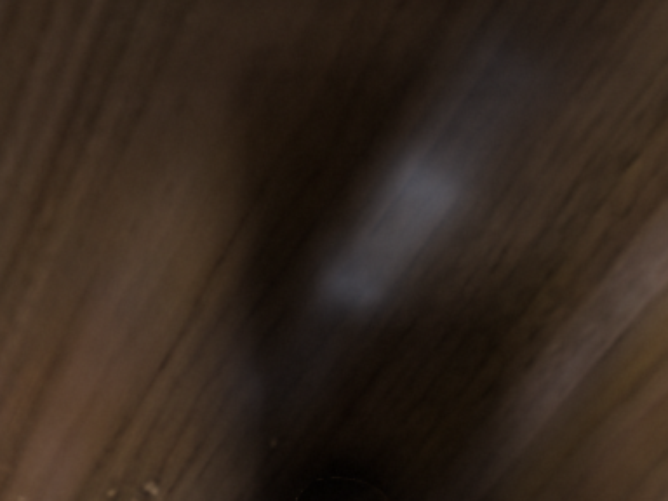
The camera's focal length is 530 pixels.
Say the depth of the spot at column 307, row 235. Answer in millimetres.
111 millimetres
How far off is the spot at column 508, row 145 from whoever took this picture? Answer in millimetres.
102 millimetres
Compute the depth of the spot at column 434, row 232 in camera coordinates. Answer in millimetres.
108 millimetres
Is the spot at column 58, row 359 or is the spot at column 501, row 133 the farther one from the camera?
The spot at column 58, row 359
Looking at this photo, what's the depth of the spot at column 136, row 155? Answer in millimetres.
110 millimetres
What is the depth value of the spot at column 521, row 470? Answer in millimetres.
120 millimetres
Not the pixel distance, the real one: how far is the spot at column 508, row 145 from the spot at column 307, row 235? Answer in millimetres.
44 millimetres
